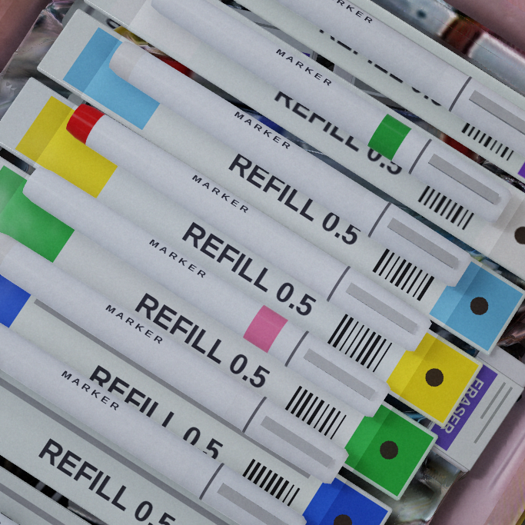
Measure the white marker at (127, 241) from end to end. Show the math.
True size ~ 9.8 cm
Edges: (29, 178), (275, 335)
Size in pixels = sqrt((275 - 29)**2 + (335 - 178)**2) = 292 px
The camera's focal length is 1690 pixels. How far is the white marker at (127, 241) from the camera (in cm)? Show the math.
Distance = focal length * true size / size in pixels = 1690 * 9.8 / 292 = 56.7 cm
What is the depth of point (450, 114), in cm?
59.0
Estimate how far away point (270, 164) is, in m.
0.572
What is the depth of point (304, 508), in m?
0.568
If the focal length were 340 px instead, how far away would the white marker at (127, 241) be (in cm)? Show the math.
Distance = focal length * true size / size in pixels = 340 * 9.8 / 292 = 11.4 cm
